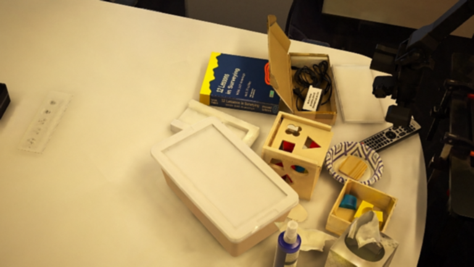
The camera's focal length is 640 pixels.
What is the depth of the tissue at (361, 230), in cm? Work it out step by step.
Real size ~ 6.6 cm
Opposite edges: (348, 233), (378, 228)
Size in pixels = sqrt((378 - 348)**2 + (233 - 228)**2) = 30 px
Distance from the camera = focal length * real size / size in pixels = 640 * 6.6 / 30 = 140.8 cm
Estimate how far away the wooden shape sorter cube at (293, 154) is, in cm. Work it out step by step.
Real size ~ 15.2 cm
Opposite edges: (263, 144), (323, 164)
Size in pixels = sqrt((323 - 263)**2 + (164 - 144)**2) = 63 px
Distance from the camera = focal length * real size / size in pixels = 640 * 15.2 / 63 = 154.4 cm
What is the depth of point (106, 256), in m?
1.488
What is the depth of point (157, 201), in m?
1.604
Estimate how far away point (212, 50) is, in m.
2.015
